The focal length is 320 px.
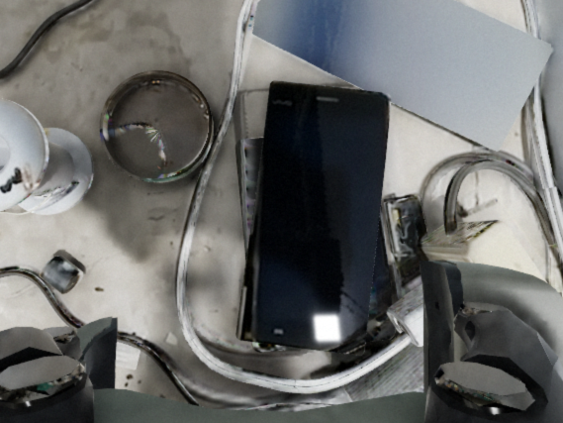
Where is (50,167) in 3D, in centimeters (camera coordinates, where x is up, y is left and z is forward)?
(2.2, 11.7, 15.5)

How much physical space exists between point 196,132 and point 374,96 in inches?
3.99

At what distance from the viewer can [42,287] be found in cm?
16.9

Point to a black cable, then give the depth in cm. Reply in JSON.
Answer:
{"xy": [43, 28], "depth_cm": 17.7}

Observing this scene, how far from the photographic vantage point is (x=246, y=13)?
0.18 metres

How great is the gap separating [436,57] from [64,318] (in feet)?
0.83

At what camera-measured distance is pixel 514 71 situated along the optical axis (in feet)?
0.59

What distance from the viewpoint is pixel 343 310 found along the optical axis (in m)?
0.17

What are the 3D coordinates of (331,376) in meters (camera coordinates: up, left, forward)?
(-0.077, -0.023, 0.151)

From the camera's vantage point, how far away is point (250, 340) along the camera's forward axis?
16.5 cm

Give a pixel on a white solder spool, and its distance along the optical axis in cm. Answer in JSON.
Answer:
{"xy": [23, 154], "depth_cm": 13.6}

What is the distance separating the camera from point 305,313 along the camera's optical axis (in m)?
0.17

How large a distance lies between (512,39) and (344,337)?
19.0cm

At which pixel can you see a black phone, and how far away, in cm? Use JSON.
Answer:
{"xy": [305, 233], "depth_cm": 16.9}

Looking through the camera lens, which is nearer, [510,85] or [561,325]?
[561,325]

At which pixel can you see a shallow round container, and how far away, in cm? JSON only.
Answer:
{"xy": [148, 109], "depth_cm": 17.8}

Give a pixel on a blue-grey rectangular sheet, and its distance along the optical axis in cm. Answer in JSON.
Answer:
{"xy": [390, 36], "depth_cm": 18.2}

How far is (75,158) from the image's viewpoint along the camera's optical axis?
175mm

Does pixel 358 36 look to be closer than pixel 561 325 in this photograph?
No

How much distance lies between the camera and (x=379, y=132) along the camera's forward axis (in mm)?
173

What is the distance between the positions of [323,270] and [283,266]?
21 millimetres
